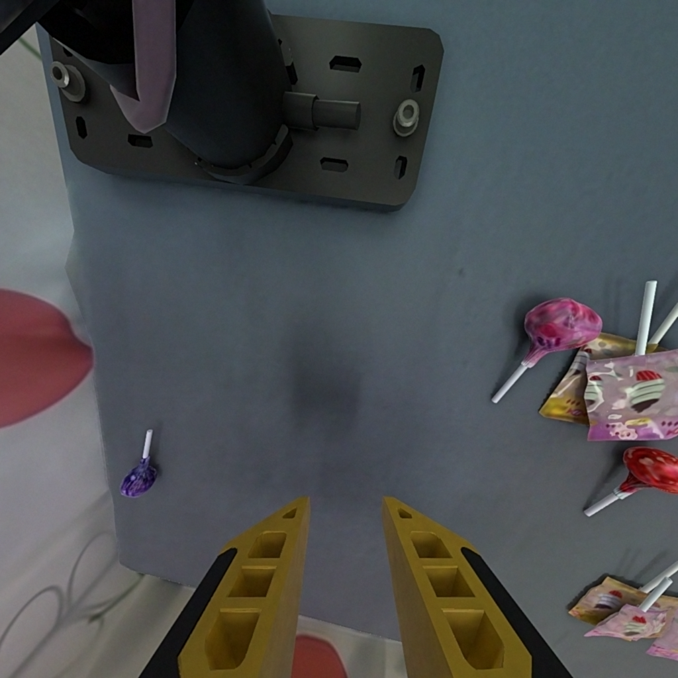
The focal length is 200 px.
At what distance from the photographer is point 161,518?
0.222m

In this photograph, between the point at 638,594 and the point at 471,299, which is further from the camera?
the point at 638,594

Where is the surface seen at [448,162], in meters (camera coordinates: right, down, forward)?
(0.063, -0.102, 0.113)

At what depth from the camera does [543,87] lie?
0.102 m

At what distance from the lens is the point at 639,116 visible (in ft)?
0.332

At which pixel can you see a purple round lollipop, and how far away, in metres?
(138,481), 0.181 metres

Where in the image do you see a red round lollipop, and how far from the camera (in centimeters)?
[642,473], 13.4 centimeters

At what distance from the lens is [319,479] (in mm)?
185

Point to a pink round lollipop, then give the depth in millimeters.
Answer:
(559, 330), 107 millimeters

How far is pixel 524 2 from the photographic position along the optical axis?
9.4 cm

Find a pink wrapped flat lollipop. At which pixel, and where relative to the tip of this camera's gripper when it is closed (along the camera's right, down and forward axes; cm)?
(625, 392), offset (17.4, -4.9, 2.3)

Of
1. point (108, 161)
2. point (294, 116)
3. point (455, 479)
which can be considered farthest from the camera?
point (455, 479)

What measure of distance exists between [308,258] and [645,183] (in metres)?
0.194

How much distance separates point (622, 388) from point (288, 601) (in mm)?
208

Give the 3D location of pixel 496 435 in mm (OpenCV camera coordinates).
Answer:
(126, 78, 157)

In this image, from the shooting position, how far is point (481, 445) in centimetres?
16.0

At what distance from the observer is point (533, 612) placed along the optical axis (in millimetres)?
207

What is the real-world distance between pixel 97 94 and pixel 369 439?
27.6 centimetres

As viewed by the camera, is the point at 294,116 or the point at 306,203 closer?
the point at 294,116

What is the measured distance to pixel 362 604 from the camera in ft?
0.756

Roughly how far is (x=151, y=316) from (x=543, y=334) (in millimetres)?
272
